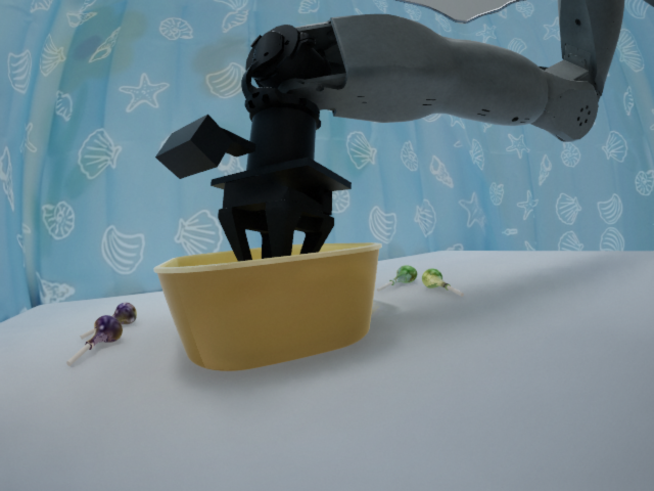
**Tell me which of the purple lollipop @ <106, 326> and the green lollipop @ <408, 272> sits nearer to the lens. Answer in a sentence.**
Out of the purple lollipop @ <106, 326> and the green lollipop @ <408, 272>, closest to the camera is the purple lollipop.

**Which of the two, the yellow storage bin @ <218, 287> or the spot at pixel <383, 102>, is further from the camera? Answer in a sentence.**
Between the spot at pixel <383, 102> and the yellow storage bin @ <218, 287>, the one that lies farther from the camera is the spot at pixel <383, 102>.

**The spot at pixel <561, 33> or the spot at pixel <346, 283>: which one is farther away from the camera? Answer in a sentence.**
From the camera's viewpoint, the farther of the spot at pixel <561, 33> and the spot at pixel <346, 283> is the spot at pixel <561, 33>.

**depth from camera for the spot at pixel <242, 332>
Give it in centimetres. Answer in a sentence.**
Measured from the camera, the spot at pixel <242, 332> is 16.2 cm away.

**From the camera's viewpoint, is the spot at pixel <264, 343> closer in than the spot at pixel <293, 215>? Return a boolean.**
True

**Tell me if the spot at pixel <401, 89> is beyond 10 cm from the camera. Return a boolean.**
True

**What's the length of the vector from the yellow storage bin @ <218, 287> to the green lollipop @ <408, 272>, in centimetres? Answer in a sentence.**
The 3D distance between the yellow storage bin @ <218, 287> and the green lollipop @ <408, 272> comes to 30.3 cm.

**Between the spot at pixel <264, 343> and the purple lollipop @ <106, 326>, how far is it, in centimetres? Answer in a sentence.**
The spot at pixel <264, 343> lies at a distance from the purple lollipop @ <106, 326> of about 16.4 cm.

